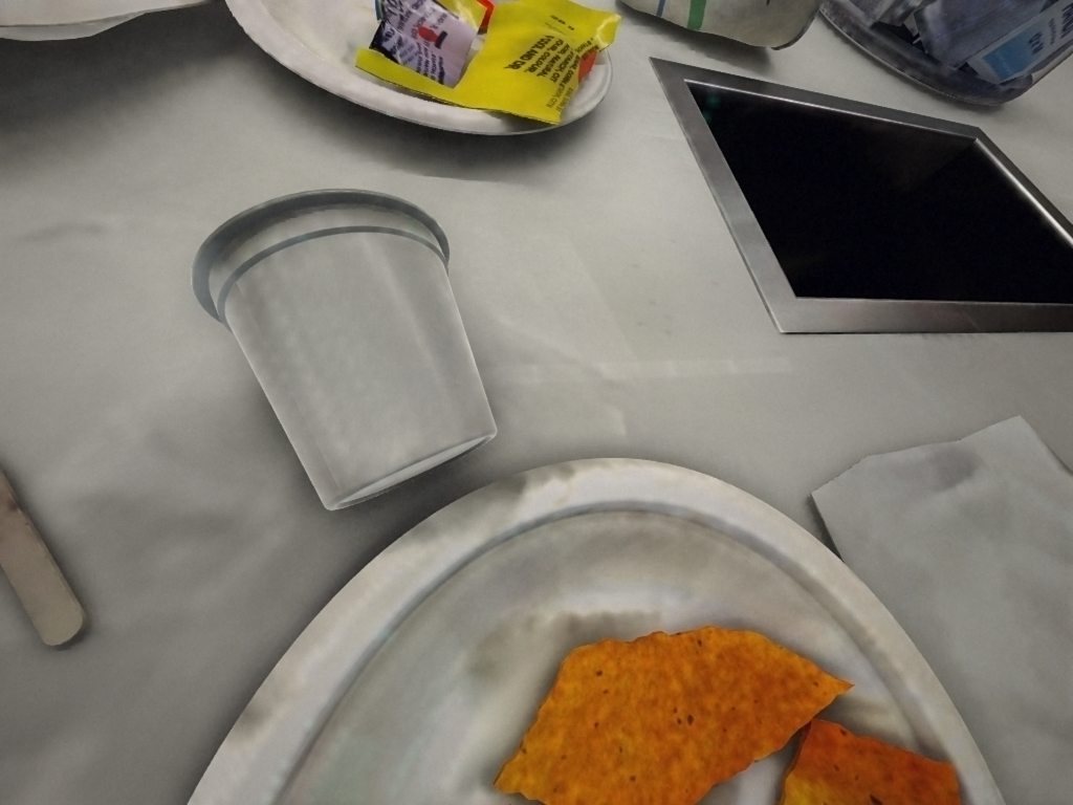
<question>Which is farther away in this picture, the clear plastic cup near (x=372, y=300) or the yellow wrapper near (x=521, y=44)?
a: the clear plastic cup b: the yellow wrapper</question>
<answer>b: the yellow wrapper</answer>
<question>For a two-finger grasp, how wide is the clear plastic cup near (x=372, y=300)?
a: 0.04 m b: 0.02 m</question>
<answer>a: 0.04 m</answer>
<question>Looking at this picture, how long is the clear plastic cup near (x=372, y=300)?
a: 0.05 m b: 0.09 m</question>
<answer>a: 0.05 m</answer>
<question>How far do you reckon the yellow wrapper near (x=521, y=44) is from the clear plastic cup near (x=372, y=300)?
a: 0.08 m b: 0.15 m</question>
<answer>b: 0.15 m</answer>
